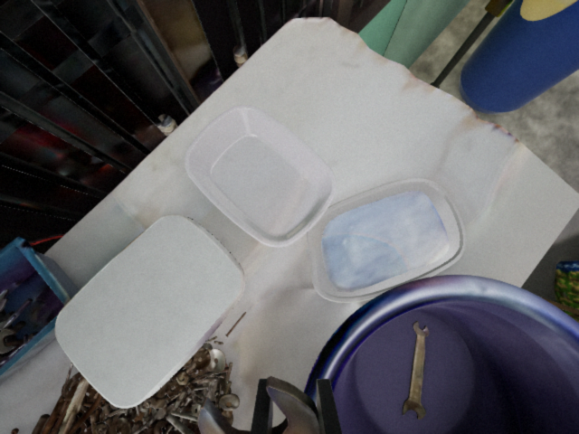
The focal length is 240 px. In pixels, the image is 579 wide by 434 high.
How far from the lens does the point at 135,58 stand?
0.354 m

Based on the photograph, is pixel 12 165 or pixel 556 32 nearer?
pixel 12 165

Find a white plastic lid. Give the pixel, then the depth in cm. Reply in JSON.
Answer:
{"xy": [181, 289], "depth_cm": 29.1}

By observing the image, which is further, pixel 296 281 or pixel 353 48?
pixel 353 48

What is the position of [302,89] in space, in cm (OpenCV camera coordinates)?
(2.3, -22.1, 42.6)

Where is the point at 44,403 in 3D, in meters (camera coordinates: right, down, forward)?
(-0.333, 0.254, 0.333)

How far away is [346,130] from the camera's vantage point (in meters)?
0.413

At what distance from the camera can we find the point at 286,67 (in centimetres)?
43.4

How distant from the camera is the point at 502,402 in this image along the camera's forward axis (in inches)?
11.98

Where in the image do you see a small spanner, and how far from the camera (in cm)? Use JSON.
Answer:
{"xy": [418, 366], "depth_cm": 34.1}

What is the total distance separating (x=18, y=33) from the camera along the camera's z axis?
0.232 metres

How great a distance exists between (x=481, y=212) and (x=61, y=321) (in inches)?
23.22

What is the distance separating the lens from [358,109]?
0.420 m

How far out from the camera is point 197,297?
29.0 centimetres

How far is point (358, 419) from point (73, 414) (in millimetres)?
362

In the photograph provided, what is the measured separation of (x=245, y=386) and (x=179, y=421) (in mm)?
92

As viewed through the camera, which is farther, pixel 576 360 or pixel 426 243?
pixel 426 243

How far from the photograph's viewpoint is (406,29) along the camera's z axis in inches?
43.11

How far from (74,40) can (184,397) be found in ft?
1.464
